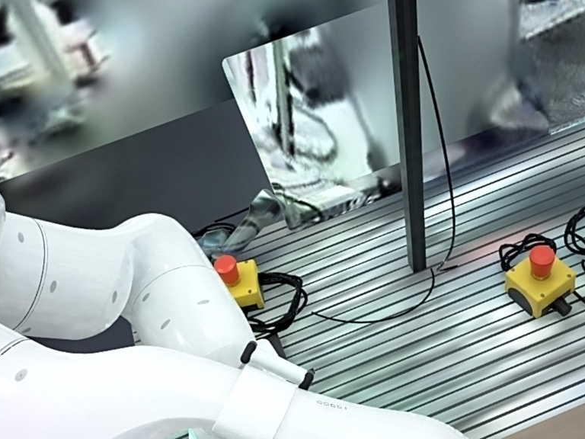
How far from the camera would you say the black cable at (429, 81) is? Answer in cm. Tell me briefly.
Roughly 81.4 centimetres from the viewpoint.
How far from the camera would you say the emergency stop button at (551, 279) is? Answer in cm. Tell me briefly.
Roughly 107.3 centimetres from the viewpoint.
How far from the camera would you say the spot at (285, 413) is? Answer in cm. Tell me briefly.
Roughly 42.1 centimetres from the viewpoint.
How far from the camera would you say the spot at (25, 275) is? Answer in cm. Tell me briefly.
Roughly 64.1 centimetres from the viewpoint.
How far from the camera would you say the spot at (518, 274) is? Answer in cm. Tell me briefly.
Roughly 109.0 centimetres from the viewpoint.
How far from the camera would you say the spot at (265, 420) is? Answer in cm. Tell me briefly.
Roughly 41.8 centimetres from the viewpoint.
hey which is further back, the spot at (161, 258) or the spot at (122, 376)
Tell me briefly.
The spot at (161, 258) is farther.
The emergency stop button at (551, 279) and the black cable at (429, 81): distance? Answer in cm. Tell me briefly.
That's roughly 42.7 centimetres.
